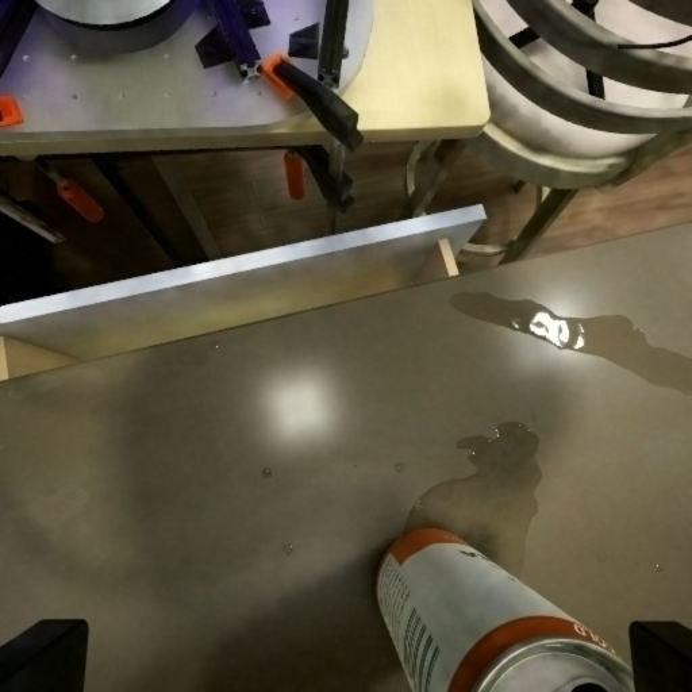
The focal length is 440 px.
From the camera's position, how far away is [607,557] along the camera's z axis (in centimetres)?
24.8

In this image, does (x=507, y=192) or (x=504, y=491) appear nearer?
(x=504, y=491)

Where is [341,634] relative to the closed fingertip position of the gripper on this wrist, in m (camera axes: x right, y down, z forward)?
(-0.004, 0.096, 0.148)

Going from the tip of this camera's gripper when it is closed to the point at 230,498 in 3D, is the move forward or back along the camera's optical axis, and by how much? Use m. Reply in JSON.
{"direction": "forward", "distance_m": 0.157}

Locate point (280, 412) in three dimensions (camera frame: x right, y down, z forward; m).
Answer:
(-0.037, 0.038, 0.250)

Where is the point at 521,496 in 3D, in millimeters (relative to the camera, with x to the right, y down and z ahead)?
(99, 85, 250)

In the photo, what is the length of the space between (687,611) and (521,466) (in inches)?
4.66

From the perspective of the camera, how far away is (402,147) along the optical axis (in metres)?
1.346

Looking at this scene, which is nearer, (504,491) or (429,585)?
(429,585)

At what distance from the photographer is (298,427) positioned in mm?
249

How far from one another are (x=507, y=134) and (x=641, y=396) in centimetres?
56.0

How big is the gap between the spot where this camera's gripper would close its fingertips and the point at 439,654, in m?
0.066

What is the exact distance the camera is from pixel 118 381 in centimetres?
24.6

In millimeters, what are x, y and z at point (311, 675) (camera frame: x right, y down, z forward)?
(-18, 167, 225)

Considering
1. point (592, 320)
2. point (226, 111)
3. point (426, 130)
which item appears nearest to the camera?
point (592, 320)

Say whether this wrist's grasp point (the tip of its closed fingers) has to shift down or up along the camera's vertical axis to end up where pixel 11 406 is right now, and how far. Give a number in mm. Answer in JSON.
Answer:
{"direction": "up", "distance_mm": 21}

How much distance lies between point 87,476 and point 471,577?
19.8 centimetres

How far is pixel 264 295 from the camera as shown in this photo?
0.575 metres

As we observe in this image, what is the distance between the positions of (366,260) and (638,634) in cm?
50.4

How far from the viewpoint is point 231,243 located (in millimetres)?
1245

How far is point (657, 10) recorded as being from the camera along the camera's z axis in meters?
0.396

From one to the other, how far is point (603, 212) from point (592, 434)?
4.427ft

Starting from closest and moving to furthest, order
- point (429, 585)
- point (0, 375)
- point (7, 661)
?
1. point (7, 661)
2. point (429, 585)
3. point (0, 375)

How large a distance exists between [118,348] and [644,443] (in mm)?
625

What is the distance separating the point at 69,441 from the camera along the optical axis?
238 mm

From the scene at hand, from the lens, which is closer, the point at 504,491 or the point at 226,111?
the point at 504,491

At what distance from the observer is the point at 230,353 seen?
0.254m
